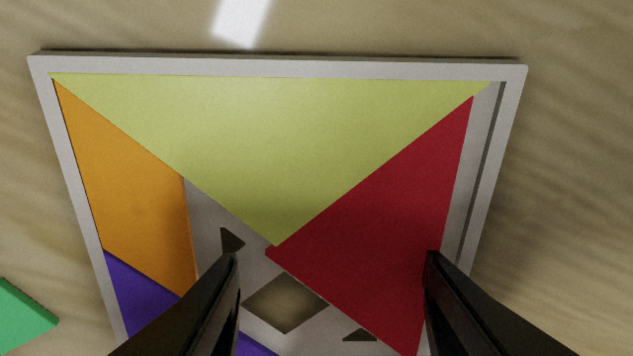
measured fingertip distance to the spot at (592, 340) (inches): 4.6
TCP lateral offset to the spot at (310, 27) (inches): left by 0.3
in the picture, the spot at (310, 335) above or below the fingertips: below
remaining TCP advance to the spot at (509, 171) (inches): 0.3
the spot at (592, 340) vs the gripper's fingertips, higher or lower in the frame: lower
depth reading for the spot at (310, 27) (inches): 4.6
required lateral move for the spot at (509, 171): right
